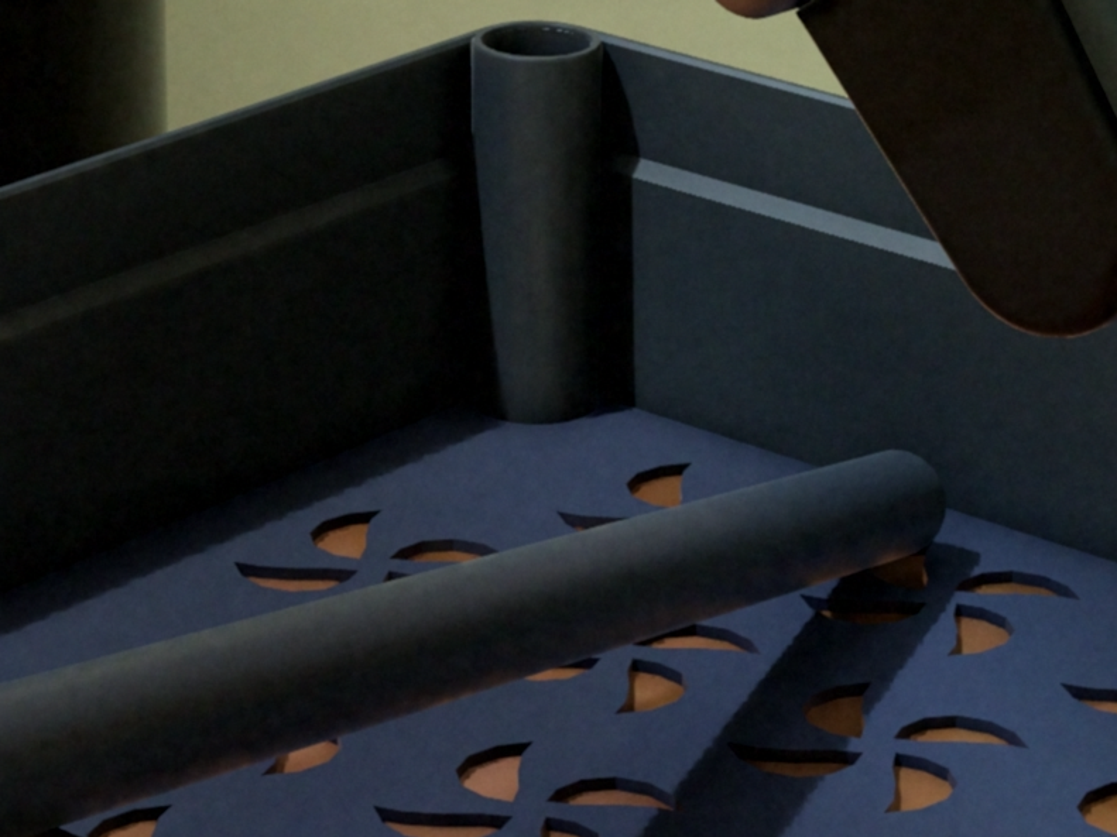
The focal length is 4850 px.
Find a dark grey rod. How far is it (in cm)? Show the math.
Pixel: (671, 566)
Edges: (440, 568), (480, 691)
Size in the image = sqrt((480 - 440)^2 + (691 - 568)^2) = 129 px
Real size ≈ 1.2 cm
Depth = focal length * real size / size in the image = 4850 * 1.2 / 129 = 45.1 cm
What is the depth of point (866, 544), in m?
0.536
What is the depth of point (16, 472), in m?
0.543
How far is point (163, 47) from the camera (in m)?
0.744
